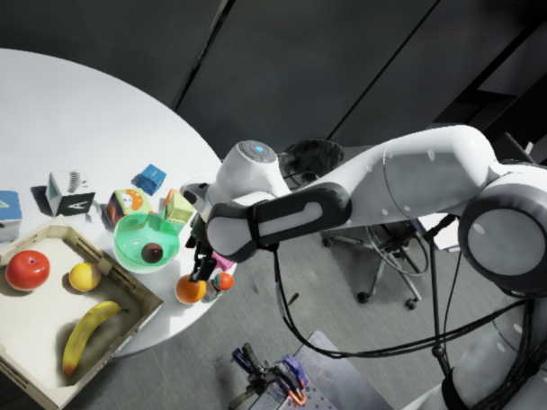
(1) Which is nearer to the camera, would you say: the yellow banana located at <89, 316> or the chair located at <395, 239>? Reply in plain English.
Solution: Of the yellow banana located at <89, 316> and the chair located at <395, 239>, nearest the camera position is the yellow banana.
(2) What's the depth of the mushroom toy cube located at <128, 204> in this frame? Reply in plain English.
Solution: Looking through the camera, the mushroom toy cube located at <128, 204> is about 101.2 cm away.
(3) Along the viewing direction, how far away is point <181, 192>? Reply in plain English.
Solution: The camera is separated from point <181, 192> by 81.3 cm.
(4) What's the depth to the red toy apple located at <24, 269>? Reply in plain English.
Solution: The red toy apple located at <24, 269> has a depth from the camera of 79.6 cm.
(5) Is the blue cube located at <148, 175> nearer than 80 cm to the camera or not? Return a boolean.
Solution: false
(6) Is point <314, 97> or is the green bowl located at <160, 230> the farther one from the camera? Reply in plain English.
Solution: Of the two, point <314, 97> and the green bowl located at <160, 230>, the farther is point <314, 97>.
